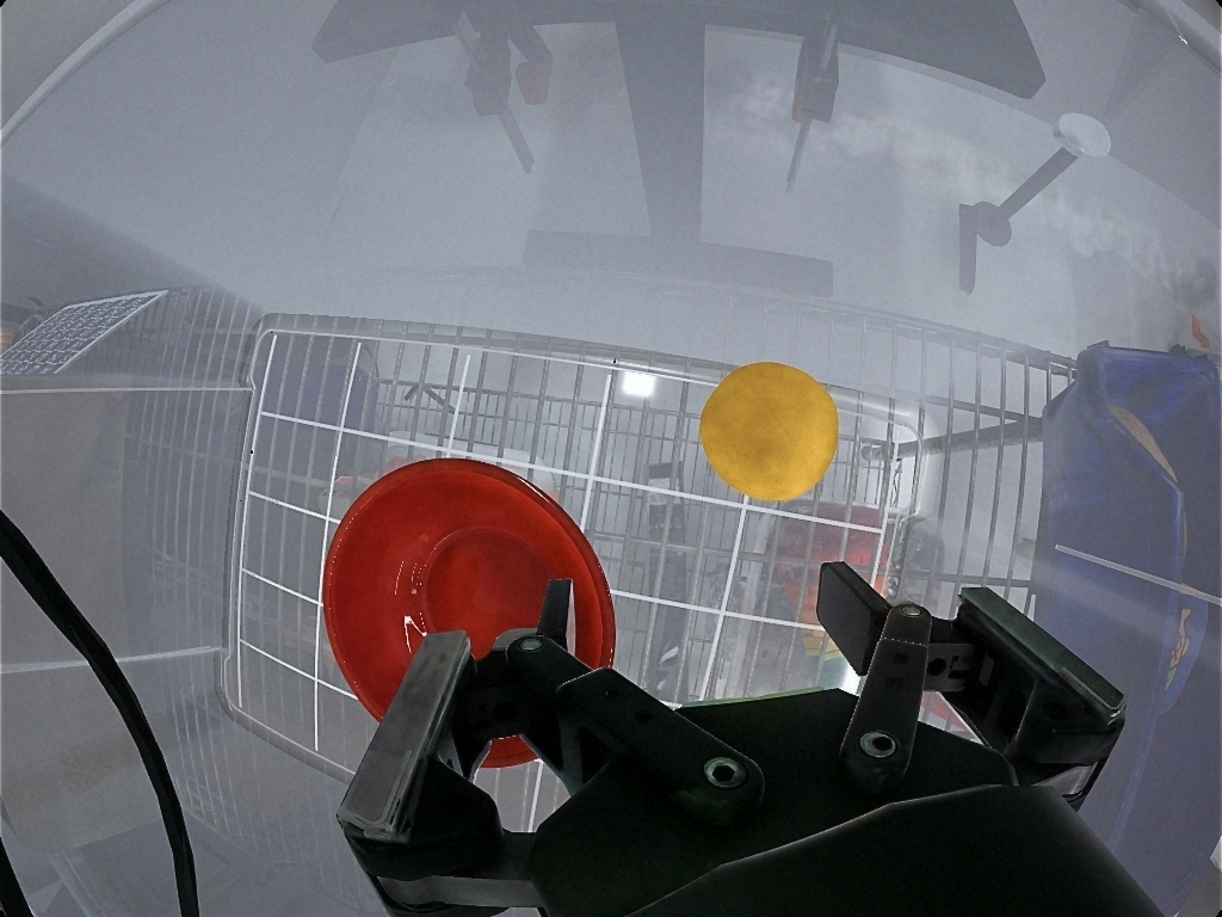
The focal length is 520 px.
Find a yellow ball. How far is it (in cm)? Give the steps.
Location: (748, 429)
Edges: (720, 380), (821, 481)
Size in pixels = √((821 - 720)² + (481 - 380)²) = 143 px
Actual size ≈ 6.5 cm
Distance = focal length × actual size / size in pixels = 520 × 6.5 / 143 = 23.6 cm
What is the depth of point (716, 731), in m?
0.084
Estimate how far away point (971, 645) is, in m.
0.103
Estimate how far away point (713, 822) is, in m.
0.061
